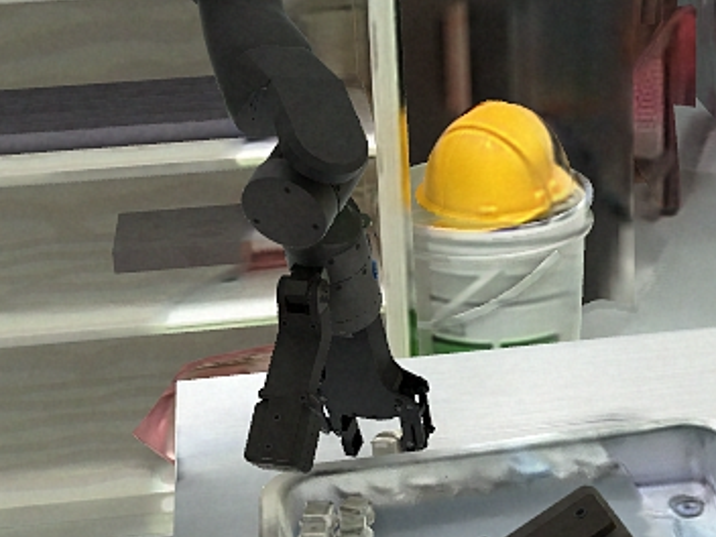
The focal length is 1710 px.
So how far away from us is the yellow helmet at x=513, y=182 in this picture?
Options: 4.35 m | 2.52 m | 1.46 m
2.52 m
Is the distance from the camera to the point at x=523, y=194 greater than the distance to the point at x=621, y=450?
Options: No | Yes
Yes
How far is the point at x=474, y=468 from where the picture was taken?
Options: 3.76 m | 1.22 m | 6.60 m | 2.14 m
1.22 m
